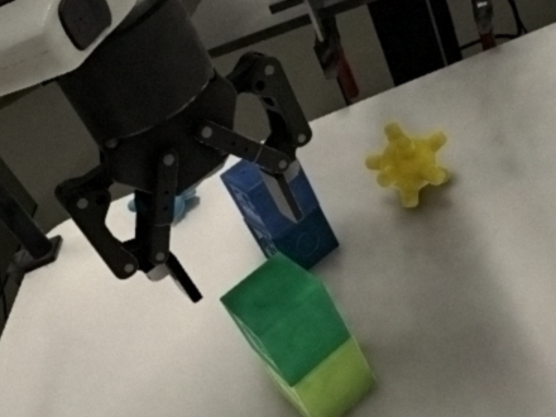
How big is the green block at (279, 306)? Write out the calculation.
Actual size ≈ 7.4 cm
Opposite edges: (251, 273), (324, 359)
Size in pixels = √((324 - 251)² + (359 - 273)²) = 113 px
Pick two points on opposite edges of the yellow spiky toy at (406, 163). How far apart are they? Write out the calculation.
Actual size ≈ 6.4 cm
Opposite edges: (388, 186), (433, 132)
Size in pixels = √((433 - 388)² + (186 - 132)²) = 70 px
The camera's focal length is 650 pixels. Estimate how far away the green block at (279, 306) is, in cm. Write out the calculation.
Distance = focal length · actual size / size in pixels = 650 · 7.4 / 113 = 42.6 cm
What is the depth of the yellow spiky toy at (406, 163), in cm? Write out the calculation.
Distance = focal length · actual size / size in pixels = 650 · 6.4 / 70 = 59.4 cm
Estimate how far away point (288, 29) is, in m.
0.799
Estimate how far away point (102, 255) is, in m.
0.345
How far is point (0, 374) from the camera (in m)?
0.672
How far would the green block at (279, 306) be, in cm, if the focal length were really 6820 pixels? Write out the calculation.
Distance = focal length · actual size / size in pixels = 6820 · 7.4 / 113 = 446.6 cm
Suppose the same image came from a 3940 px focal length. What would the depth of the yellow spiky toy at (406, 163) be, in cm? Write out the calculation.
Distance = focal length · actual size / size in pixels = 3940 · 6.4 / 70 = 360.2 cm
